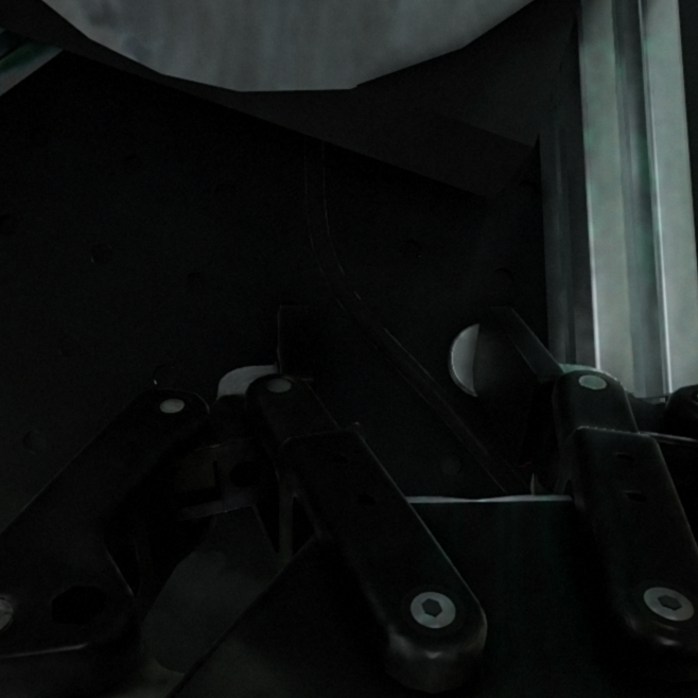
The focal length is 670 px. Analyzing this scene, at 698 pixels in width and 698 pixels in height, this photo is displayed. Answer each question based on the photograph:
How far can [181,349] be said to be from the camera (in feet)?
0.553

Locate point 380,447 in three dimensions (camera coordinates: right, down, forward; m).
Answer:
(0.008, 0.025, 0.169)

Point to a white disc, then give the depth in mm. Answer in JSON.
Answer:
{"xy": [463, 373], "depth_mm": 171}

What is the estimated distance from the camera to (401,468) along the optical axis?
0.551 feet

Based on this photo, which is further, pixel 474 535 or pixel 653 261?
pixel 653 261

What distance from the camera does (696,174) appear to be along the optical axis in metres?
0.193

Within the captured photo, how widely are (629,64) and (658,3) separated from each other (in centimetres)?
1.3

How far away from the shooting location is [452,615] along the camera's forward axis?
0.221 feet

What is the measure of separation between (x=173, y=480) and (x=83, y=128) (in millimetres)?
113

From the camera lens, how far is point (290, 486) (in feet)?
0.310

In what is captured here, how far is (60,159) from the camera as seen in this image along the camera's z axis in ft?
0.577

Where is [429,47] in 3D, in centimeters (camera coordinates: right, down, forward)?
(1.5, -5.9, 13.9)

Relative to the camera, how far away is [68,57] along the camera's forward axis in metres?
0.184

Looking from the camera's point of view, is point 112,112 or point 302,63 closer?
point 302,63

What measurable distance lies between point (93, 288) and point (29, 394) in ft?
0.103

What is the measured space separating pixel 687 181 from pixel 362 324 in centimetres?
8.0

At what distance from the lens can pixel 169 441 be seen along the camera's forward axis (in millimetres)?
102

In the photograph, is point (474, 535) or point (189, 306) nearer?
point (474, 535)
